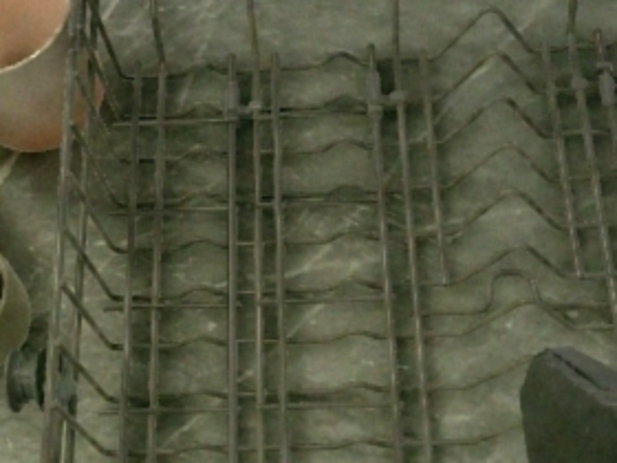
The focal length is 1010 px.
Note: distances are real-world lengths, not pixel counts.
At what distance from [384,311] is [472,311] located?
0.152 feet

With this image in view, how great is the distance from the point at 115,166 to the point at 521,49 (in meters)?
0.252

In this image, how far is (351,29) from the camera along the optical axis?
24.89 inches

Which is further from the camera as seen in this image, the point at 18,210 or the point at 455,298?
the point at 18,210

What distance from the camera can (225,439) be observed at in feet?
1.716

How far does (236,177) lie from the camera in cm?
59.2

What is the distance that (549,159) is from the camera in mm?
583

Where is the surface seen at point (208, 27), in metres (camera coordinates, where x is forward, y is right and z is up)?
(0.641, -0.063, 0.128)

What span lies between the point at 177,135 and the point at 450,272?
0.599 feet

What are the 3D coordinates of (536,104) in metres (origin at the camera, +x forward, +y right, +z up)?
(0.599, 0.132, 0.073)

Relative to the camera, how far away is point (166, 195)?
590 millimetres

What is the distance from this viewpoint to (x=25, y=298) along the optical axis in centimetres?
53.7

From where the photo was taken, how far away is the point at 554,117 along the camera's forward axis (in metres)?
0.583

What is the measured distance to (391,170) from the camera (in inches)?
23.09

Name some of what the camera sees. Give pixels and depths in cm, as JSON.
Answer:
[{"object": "grey wire dish rack", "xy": [53, 395], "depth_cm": 44.0}]

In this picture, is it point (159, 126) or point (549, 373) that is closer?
point (549, 373)

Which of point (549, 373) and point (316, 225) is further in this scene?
point (316, 225)

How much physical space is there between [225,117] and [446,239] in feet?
0.476
